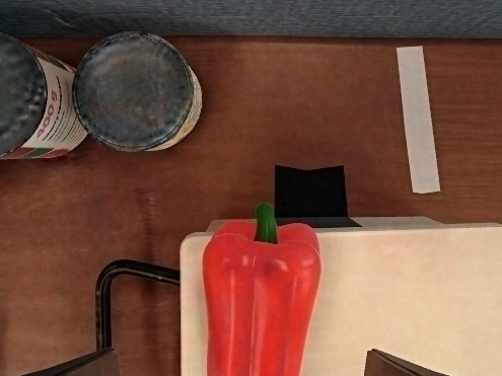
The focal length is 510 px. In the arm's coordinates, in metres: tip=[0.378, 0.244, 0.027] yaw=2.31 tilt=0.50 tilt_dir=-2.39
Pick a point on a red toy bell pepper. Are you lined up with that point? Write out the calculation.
Red toy bell pepper: pixel (251, 334)
Going straight down, the gripper lands at: (243, 330)
Gap right in the picture ≈ 0.003 m
Gap up in the picture ≈ -0.001 m
Picture right, in the arm's axes = (cos(yaw), sin(yaw)) = (cos(2.31), sin(2.31)) = (-0.674, 0.739)
Picture up, in the arm's axes = (-sin(yaw), cos(yaw)) = (-0.739, -0.674)
Move = gap right × picture right + gap up × picture up = 0.003 × (-0.674, 0.739) + (-0.001) × (-0.739, -0.674) = (-0.001, 0.003) m
New position = tip + move = (0.378, 0.244) + (-0.001, 0.003) = (0.377, 0.247) m
Distance to move = √((-0.001)² + 0.003²) = 0.003 m
Lined up (within 0.02 m)? 0.003 < 0.02, so yes
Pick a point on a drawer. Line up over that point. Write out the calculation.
Drawer: pixel (153, 275)
Going straight down, the gripper lands at: (243, 330)
Gap right in the picture ≈ -0.051 m
Gap up in the picture ≈ -0.005 m, after correcting for the viewing angle (in raw pixels, the point is above the landing spot)
Picture right, in the arm's axes = (cos(yaw), sin(yaw)) = (cos(2.31), sin(2.31)) = (-0.674, 0.739)
Picture up, in the arm's axes = (-sin(yaw), cos(yaw)) = (-0.739, -0.674)
Move = gap right × picture right + gap up × picture up = -0.051 × (-0.674, 0.739) + (-0.005) × (-0.739, -0.674) = (0.038, -0.034) m
New position = tip + move = (0.378, 0.244) + (0.038, -0.034) = (0.416, 0.210) m
Distance to move = √(0.038² + (-0.034)²) = 0.051 m
Lined up already (within 0.02 m)? 0.051 ≥ 0.02, so no
